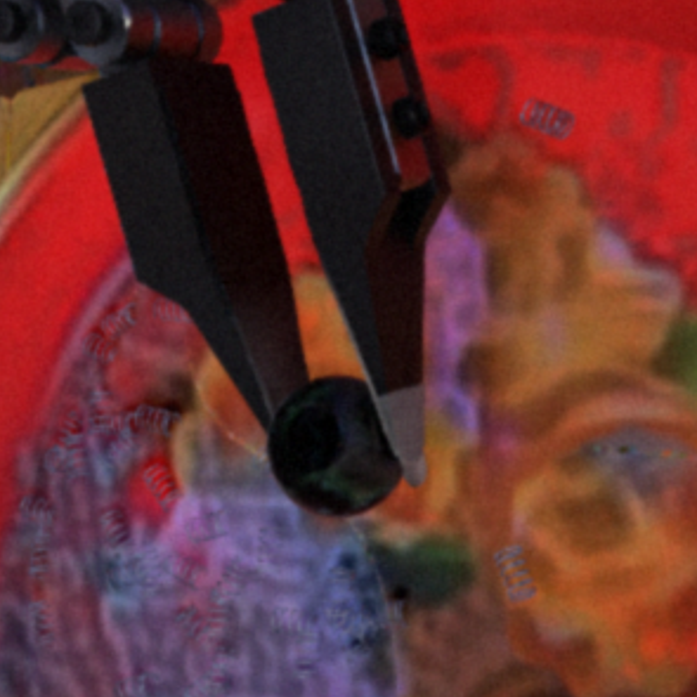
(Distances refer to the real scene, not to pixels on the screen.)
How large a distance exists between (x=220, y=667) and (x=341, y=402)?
0.311ft

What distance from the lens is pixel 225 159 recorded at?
0.737 feet

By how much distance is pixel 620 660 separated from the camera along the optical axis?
256 millimetres

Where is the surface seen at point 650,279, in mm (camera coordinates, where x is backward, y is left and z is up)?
(-266, -47, 11)

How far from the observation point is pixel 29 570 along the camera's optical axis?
0.32m

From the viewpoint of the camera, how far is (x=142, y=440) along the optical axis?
30.7 cm

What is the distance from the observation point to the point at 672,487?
25.7 centimetres

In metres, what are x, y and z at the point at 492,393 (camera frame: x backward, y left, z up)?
(-0.277, -0.024, -0.007)

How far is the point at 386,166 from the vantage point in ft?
0.67

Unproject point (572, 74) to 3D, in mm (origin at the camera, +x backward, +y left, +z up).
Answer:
(-280, -37, 45)

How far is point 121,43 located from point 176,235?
24mm

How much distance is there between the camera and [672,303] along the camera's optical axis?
0.864 ft

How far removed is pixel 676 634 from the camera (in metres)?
0.25

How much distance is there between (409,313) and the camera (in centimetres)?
21.8
